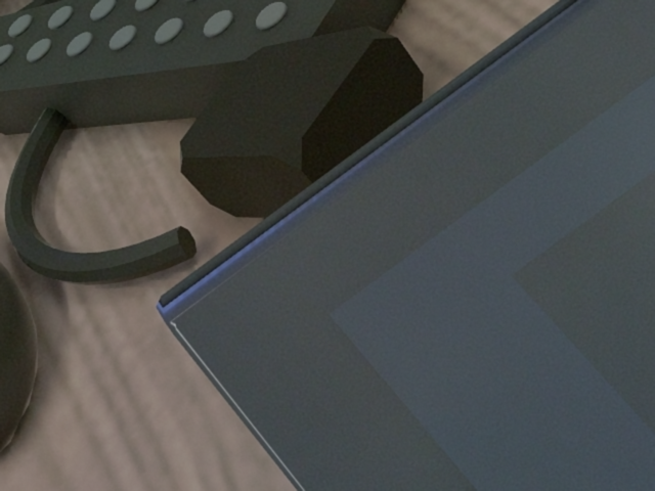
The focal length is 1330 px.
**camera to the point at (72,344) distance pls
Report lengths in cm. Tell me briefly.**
I'd estimate 32.0 cm.

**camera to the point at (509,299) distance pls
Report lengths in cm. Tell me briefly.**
I'd estimate 12.2 cm.

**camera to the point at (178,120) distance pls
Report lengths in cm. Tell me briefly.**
I'd estimate 36.0 cm.

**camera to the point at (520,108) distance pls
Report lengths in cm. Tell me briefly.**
I'd estimate 12.6 cm.

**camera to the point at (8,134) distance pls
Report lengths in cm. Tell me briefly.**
I'd estimate 40.7 cm.

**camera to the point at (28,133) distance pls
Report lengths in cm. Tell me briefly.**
I'd estimate 40.3 cm.

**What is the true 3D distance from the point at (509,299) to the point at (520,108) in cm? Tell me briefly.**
They're about 1.8 cm apart.

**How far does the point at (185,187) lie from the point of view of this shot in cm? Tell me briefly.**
Approximately 33.7 cm.

